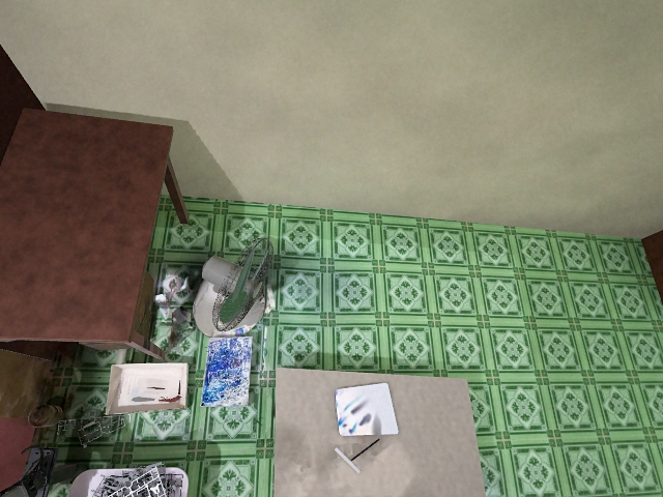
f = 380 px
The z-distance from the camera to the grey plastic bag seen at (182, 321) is 1.82 metres.
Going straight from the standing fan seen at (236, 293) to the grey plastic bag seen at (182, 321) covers 0.51 metres.
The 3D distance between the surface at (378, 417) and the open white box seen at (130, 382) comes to 1.10 metres.
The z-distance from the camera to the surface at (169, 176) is 1.64 metres.
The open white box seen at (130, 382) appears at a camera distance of 1.68 metres.
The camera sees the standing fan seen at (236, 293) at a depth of 1.48 metres.
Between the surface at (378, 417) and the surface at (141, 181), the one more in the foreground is the surface at (141, 181).
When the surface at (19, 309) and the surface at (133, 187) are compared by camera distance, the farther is the surface at (133, 187).
